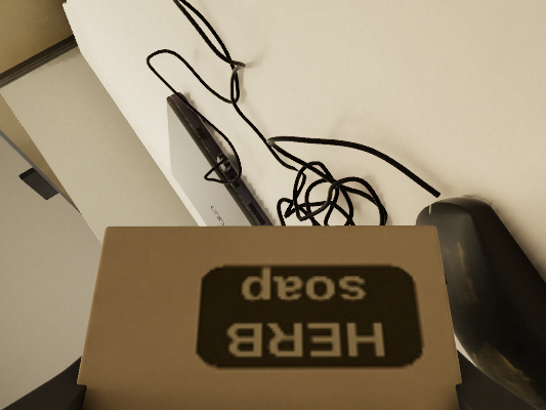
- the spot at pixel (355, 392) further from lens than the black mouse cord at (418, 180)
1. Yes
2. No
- 2
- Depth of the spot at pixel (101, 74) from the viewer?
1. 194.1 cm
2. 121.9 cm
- 2
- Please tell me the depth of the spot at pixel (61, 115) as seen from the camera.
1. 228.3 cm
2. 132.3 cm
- 2
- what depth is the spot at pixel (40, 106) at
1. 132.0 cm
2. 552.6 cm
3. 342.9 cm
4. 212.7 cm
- 1
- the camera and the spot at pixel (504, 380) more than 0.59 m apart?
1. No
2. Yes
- 1
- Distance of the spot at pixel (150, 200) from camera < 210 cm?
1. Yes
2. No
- 1
